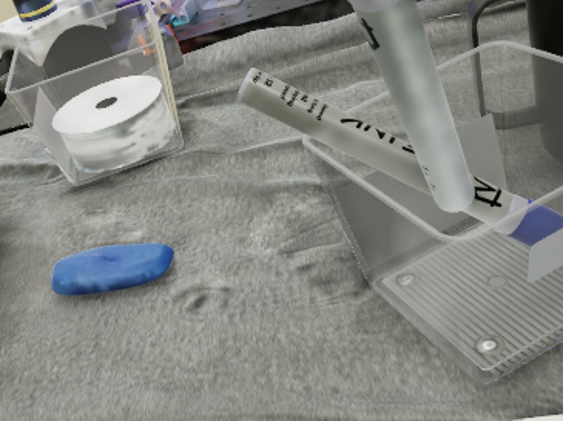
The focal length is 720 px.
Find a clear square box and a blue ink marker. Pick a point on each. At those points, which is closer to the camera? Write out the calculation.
Clear square box: at (97, 70), depth ≈ 43.6 cm
Blue ink marker: at (333, 134), depth ≈ 27.5 cm
Depths: 27.5 < 43.6
Answer: blue ink marker
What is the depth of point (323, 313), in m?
0.32
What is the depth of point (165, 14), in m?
0.68
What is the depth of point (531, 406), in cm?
25.3
